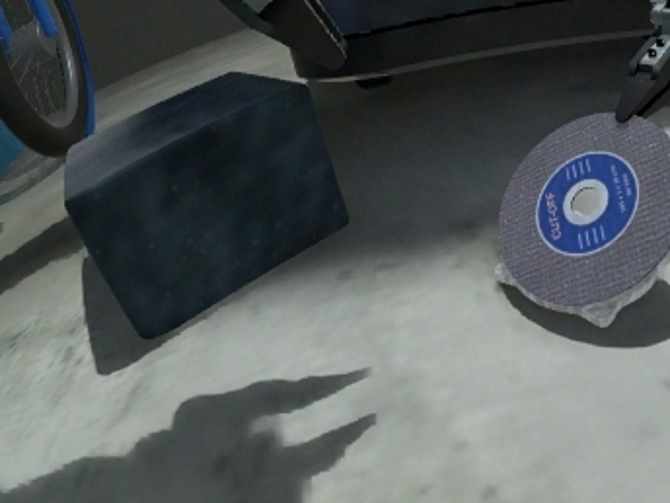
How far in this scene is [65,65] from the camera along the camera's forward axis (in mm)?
1267

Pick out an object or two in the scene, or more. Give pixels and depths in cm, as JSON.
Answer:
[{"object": "grey grinding disc", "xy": [608, 264], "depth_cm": 20.7}]

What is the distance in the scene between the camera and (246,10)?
0.17 meters

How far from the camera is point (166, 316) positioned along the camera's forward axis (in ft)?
1.10

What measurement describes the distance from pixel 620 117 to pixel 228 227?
243 mm

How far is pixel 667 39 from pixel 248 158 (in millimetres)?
258

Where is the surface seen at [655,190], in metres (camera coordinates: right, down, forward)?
(0.141, -0.028, 0.199)

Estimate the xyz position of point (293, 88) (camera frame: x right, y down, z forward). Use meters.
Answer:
(-0.031, -0.104, 0.330)

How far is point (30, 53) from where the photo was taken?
3.386 ft

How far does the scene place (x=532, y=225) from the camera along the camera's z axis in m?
0.25

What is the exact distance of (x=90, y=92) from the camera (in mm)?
1365

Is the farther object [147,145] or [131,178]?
[147,145]

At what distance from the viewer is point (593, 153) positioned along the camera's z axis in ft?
0.77

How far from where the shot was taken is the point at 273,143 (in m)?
0.33

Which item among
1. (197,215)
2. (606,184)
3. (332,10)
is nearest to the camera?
(606,184)

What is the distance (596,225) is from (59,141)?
1.16m

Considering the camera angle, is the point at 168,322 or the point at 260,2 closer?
the point at 260,2

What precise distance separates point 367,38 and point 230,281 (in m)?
0.30
